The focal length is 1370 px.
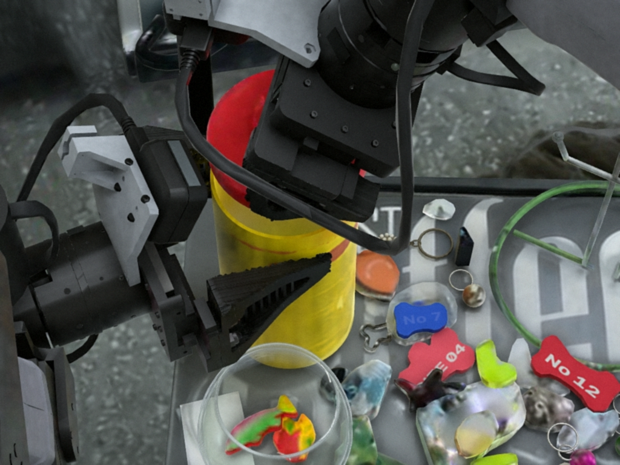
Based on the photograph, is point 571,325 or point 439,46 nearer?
point 439,46

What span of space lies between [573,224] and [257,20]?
36.7cm

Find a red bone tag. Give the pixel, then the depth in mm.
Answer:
(590,382), 844 mm

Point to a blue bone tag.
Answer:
(412, 323)

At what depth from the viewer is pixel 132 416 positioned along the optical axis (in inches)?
49.08

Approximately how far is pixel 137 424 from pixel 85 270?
544 millimetres

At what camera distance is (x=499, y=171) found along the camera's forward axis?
4.544 ft

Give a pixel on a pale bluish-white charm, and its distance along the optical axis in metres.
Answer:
(580,425), 0.832 metres

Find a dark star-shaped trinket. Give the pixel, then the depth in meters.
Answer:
(430, 390), 0.838 meters

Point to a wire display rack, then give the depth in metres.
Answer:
(557,138), 0.783 metres

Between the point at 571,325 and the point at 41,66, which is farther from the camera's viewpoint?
the point at 41,66

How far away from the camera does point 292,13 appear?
24.81 inches

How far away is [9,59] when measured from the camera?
144.9cm

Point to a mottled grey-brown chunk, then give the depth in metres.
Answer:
(544, 405), 0.835 metres

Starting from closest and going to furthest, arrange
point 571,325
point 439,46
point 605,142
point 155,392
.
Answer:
point 439,46
point 571,325
point 155,392
point 605,142

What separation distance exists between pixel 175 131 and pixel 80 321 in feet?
0.399

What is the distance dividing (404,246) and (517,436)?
0.331 m

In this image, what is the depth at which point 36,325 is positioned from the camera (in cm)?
72.0

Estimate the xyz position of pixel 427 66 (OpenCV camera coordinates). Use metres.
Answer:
(0.052, -0.073, 0.608)

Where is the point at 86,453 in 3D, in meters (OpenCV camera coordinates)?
(-0.200, 0.198, 1.228)

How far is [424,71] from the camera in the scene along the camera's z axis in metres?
0.614

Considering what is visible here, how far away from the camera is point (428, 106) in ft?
4.672

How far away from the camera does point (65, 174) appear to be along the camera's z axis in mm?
1377
